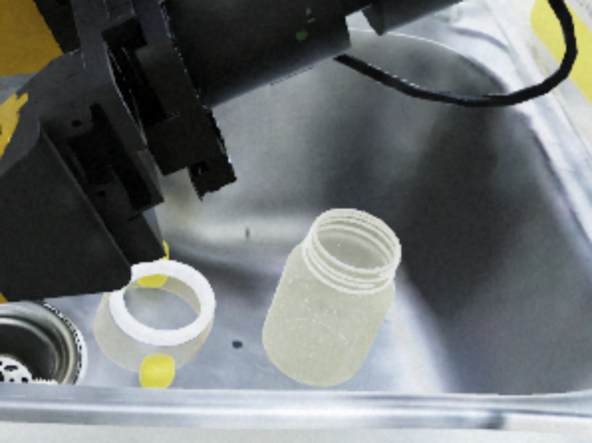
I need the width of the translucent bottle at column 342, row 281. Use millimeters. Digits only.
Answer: 74
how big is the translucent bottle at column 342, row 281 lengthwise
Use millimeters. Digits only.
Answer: 126
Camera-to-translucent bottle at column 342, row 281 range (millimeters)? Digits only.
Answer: 623
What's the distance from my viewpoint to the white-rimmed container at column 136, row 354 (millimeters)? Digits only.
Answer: 655
